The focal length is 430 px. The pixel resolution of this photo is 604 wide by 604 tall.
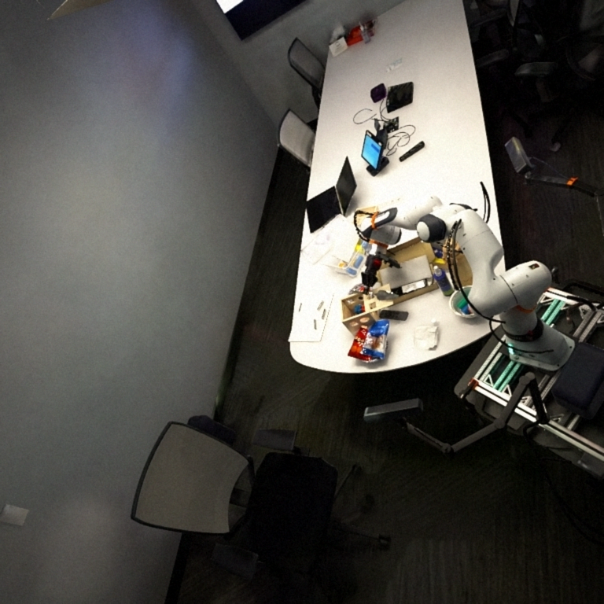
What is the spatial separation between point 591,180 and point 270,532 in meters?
2.85

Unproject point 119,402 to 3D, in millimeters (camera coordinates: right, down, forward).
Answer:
(-1110, 611, 2634)

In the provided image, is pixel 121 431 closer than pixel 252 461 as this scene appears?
No

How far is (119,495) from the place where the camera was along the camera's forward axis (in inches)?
98.67

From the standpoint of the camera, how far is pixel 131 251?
9.694ft

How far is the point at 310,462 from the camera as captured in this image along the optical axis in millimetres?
2092

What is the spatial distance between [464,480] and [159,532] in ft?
6.07

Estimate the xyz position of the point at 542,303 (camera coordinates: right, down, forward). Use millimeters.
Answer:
(924, 8, 1662)

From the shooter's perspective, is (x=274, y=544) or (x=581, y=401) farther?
(x=274, y=544)

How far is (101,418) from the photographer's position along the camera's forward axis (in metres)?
2.51

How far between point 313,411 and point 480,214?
5.360 ft

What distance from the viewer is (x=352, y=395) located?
283.3cm

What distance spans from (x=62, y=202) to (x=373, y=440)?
2343mm

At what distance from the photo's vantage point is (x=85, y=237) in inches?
105.14

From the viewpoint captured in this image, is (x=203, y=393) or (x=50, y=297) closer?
(x=50, y=297)

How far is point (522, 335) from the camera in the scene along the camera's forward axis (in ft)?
4.83

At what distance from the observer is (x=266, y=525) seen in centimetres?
203.8
